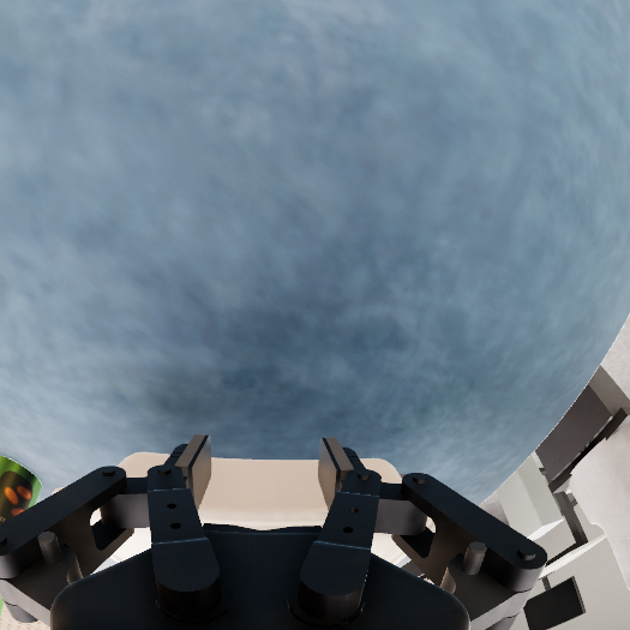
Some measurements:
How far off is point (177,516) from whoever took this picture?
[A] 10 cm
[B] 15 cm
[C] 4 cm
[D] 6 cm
[D] 6 cm
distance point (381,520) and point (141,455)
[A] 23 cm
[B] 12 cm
[B] 12 cm
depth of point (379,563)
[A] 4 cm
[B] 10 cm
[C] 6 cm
[C] 6 cm
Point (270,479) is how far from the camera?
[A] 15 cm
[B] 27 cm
[A] 15 cm
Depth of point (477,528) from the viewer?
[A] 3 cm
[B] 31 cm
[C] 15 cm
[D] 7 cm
[D] 7 cm
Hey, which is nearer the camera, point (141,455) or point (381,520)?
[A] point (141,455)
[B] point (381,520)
[B] point (381,520)
